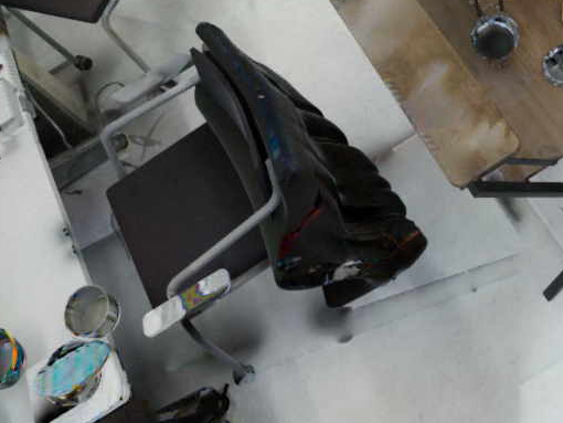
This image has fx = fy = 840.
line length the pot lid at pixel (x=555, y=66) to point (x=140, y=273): 1.12 metres
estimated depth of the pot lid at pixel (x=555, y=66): 1.66 metres
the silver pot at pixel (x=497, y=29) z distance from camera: 1.63 metres
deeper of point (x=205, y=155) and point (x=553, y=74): point (x=205, y=155)
